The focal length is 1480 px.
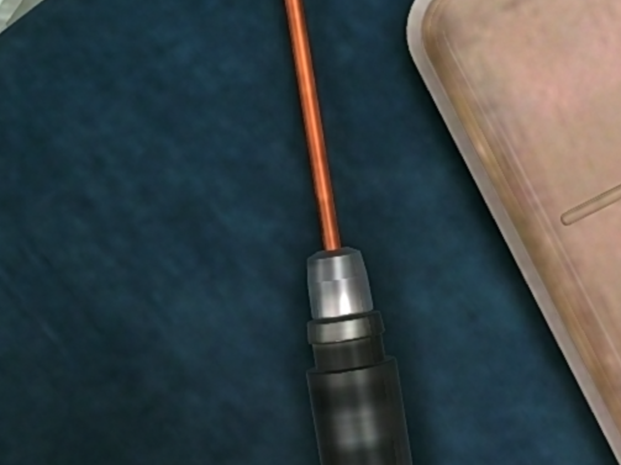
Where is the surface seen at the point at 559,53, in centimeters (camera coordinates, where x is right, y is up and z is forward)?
(4.4, 3.1, 25.9)

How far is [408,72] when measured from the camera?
28.6 centimetres

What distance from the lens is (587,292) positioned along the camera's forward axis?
261 millimetres

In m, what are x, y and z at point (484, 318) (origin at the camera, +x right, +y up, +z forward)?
(0.034, -0.017, 0.287)

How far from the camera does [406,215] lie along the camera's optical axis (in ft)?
0.944

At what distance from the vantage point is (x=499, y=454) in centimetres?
28.8

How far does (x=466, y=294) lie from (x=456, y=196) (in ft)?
0.062

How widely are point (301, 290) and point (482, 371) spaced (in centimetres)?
3.9

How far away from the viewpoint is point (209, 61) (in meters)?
0.290

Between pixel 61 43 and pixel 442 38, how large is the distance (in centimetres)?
7.8

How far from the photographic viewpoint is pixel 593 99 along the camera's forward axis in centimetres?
25.9

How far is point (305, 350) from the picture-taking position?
0.954 feet

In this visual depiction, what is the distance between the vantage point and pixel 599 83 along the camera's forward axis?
0.850 feet

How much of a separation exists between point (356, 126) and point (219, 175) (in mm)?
29

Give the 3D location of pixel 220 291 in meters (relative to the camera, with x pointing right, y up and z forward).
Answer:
(-0.018, -0.012, 0.292)

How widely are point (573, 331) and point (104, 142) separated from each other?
0.099 metres

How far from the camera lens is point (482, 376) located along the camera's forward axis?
0.943ft
